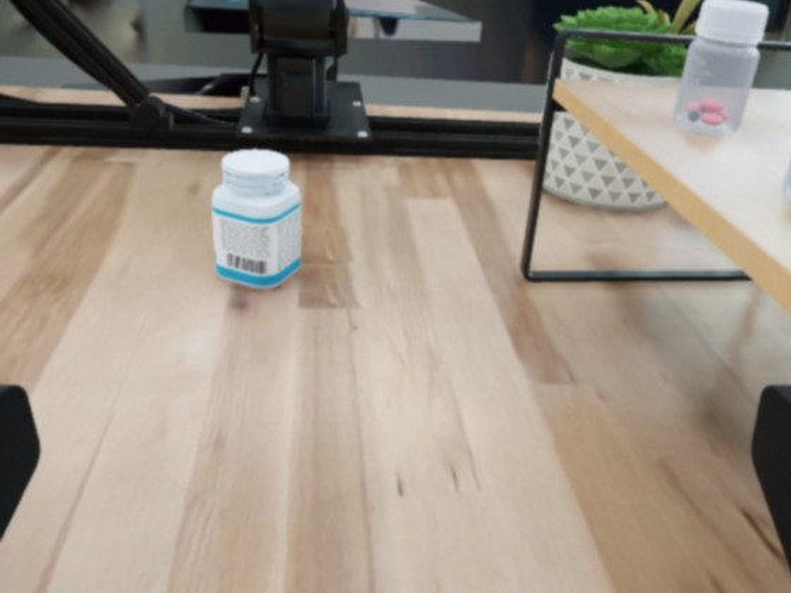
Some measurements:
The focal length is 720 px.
For a two-finger grasp, how wide is the white medicine bottle at (247, 247)?
A: 5.6 centimeters B: 3.0 centimeters
A: 5.6 centimeters
In this picture, how far from the camera is the white medicine bottle at (247, 247)?
A: 45.7 centimeters B: 21.8 centimeters
A: 45.7 centimeters
